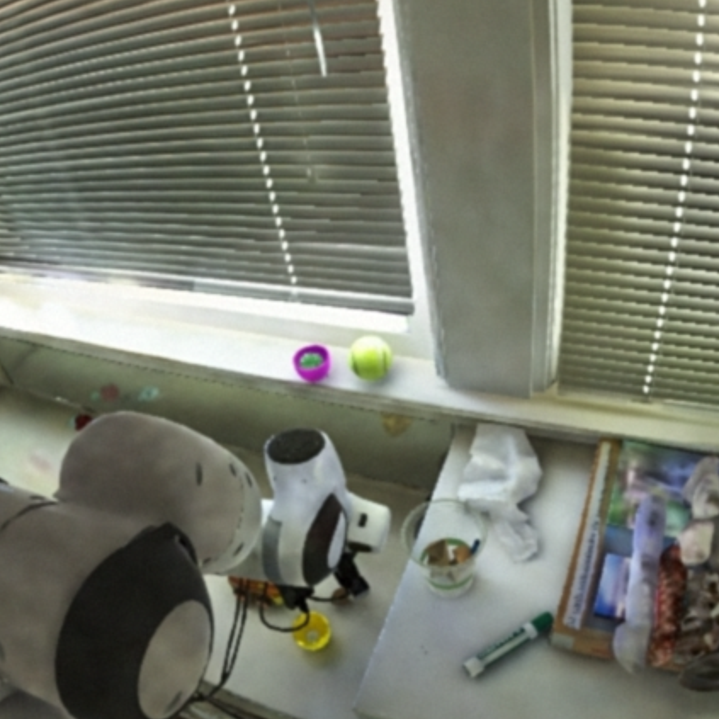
the clear cup @ x=444, y=517 range from camera: 70.0 cm.
Euclidean point x=383, y=565–the clear cup @ x=444, y=517: 33.4 cm.
d(point x=22, y=626, point x=33, y=463): 121.1 cm.
distance camera to point x=33, y=463: 129.5 cm.
